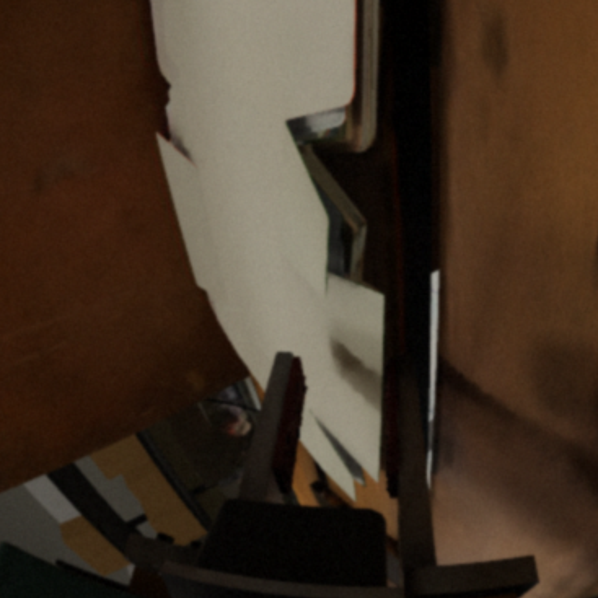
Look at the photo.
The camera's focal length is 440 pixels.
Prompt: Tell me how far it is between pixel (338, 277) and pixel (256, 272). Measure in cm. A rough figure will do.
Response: 7 centimetres.

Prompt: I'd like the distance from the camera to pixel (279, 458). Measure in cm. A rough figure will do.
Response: 11 centimetres.

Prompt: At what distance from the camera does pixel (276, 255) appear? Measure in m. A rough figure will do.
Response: 0.15 metres.

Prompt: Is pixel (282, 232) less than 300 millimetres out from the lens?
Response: Yes.

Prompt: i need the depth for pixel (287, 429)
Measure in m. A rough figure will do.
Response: 0.12 metres.

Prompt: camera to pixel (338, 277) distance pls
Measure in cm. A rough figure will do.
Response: 12 centimetres.

